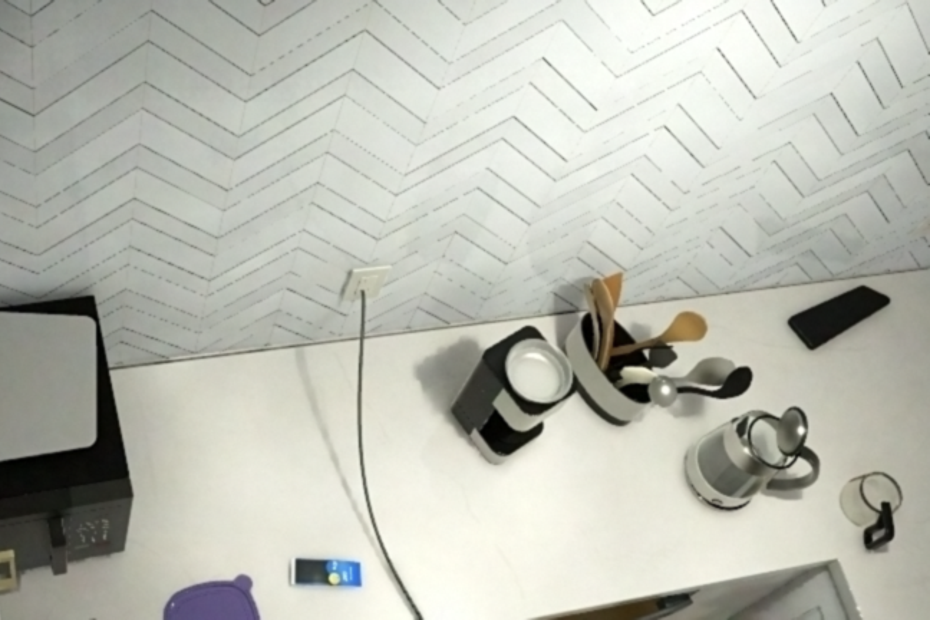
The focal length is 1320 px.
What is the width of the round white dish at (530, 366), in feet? 0.4
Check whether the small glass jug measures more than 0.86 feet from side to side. nope
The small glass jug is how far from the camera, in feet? 8.9
